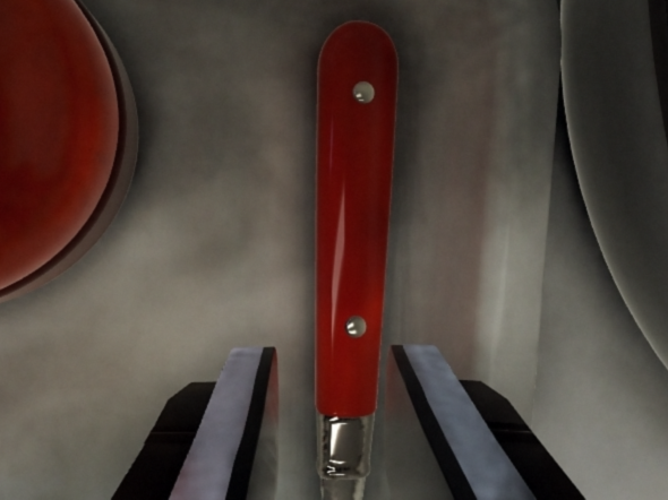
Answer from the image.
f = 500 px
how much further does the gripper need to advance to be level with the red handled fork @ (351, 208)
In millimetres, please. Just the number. 35
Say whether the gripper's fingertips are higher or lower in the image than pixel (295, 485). Higher.
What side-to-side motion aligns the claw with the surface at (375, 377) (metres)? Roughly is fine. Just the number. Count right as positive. +0.01
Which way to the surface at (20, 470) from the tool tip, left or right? left
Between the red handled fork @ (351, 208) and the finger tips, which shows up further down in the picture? The finger tips.
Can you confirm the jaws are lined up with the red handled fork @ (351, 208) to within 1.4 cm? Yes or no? No.
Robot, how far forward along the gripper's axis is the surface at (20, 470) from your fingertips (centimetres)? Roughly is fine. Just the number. 2
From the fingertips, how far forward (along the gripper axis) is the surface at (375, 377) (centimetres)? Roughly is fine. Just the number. 3
